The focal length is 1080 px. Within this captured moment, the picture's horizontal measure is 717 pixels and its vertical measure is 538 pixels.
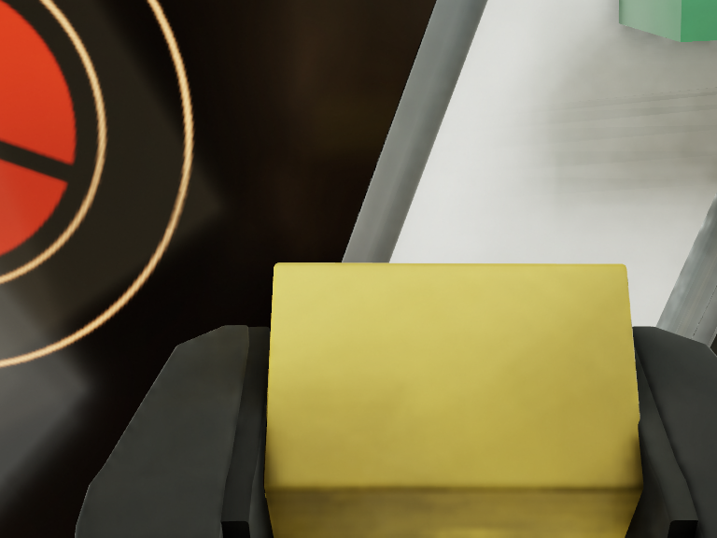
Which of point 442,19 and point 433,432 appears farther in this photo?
point 442,19

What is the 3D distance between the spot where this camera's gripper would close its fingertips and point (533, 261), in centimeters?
6.5

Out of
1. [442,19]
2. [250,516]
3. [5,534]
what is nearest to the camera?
[250,516]

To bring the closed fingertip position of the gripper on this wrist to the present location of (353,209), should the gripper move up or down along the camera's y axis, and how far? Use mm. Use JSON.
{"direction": "up", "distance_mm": 26}

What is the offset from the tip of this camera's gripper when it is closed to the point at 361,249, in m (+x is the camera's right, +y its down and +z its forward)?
(-0.010, -0.019, 0.055)

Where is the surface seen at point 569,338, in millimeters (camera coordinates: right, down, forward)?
(23, 8, 120)

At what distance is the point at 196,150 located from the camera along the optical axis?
18.9 centimetres

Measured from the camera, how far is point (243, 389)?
0.399 ft

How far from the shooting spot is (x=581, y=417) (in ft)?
0.382

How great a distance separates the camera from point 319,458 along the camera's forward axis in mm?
115

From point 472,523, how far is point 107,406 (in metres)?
0.102

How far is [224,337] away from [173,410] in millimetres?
15

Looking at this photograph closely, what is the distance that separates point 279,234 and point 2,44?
57mm

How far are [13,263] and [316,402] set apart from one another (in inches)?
3.85

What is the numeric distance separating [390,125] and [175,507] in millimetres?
98

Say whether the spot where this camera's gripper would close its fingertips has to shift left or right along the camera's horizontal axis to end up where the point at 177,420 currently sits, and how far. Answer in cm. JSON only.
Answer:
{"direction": "left", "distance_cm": 3.0}

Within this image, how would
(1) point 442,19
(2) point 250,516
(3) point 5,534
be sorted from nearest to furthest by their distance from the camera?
(2) point 250,516 → (1) point 442,19 → (3) point 5,534

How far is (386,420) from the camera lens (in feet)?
0.383

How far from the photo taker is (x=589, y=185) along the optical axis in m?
0.194

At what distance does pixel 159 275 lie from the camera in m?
0.196

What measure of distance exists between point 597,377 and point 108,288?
0.106 metres

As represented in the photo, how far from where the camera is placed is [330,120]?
18.8 centimetres

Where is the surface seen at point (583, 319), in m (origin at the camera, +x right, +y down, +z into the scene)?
(0.025, 0.006, 0.121)

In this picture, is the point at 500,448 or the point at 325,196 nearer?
the point at 500,448

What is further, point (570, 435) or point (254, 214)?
point (254, 214)

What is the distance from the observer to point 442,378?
0.389ft

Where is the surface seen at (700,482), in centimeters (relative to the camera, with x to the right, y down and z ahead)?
(3.4, 2.1, 10.7)
